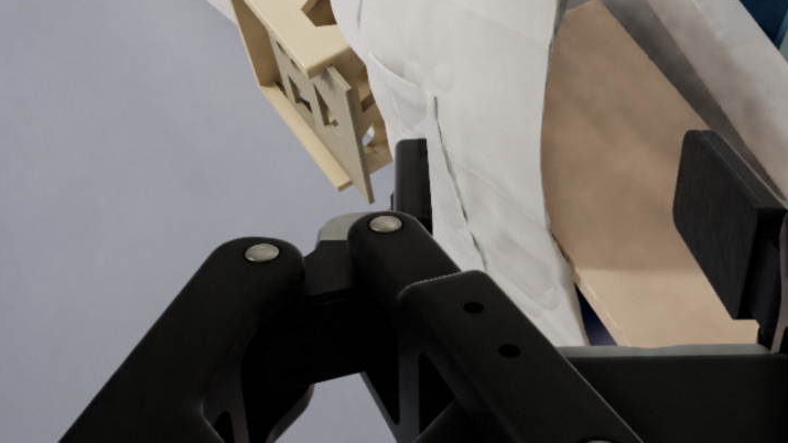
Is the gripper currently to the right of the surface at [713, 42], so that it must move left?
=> No.
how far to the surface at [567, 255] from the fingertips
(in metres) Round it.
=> It measures 0.06 metres.
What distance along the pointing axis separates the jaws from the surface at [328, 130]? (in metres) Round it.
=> It's 0.41 metres.
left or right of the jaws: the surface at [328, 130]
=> left
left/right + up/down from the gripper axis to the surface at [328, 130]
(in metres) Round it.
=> Shift 0.08 metres to the left and 0.16 metres down.
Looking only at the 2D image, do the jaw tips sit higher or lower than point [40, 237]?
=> The jaw tips are higher in the 2D image.
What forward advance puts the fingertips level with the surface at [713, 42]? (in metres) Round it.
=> It's 0.07 metres.
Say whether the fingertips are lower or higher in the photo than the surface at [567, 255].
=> The fingertips are higher in the photo.
